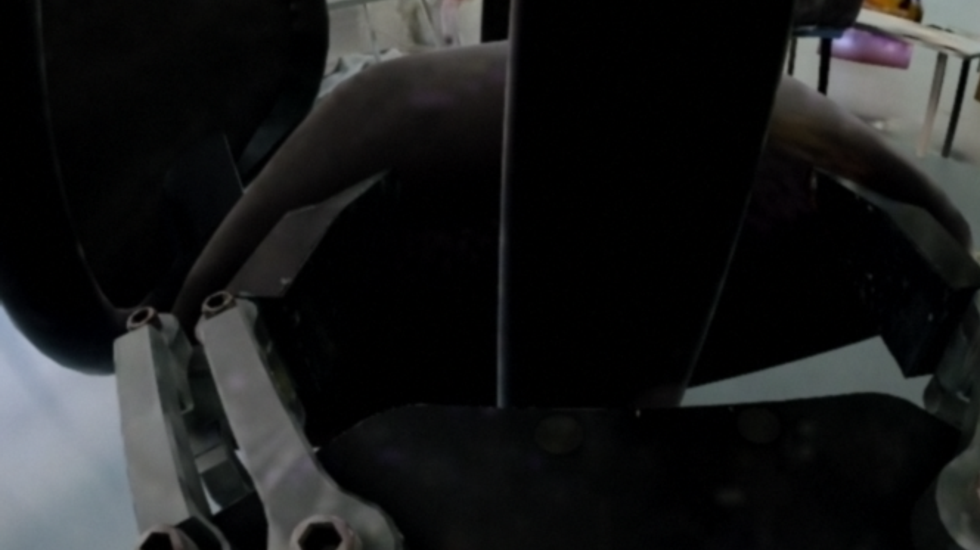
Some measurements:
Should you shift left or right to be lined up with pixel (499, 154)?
Confirmed: left.
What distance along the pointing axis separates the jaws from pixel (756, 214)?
76 mm ahead.
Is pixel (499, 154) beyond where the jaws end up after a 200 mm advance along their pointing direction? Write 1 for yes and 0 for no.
0
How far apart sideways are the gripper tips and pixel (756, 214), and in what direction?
My estimate is 76 mm right.
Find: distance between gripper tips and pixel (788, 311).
128 mm, roughly.
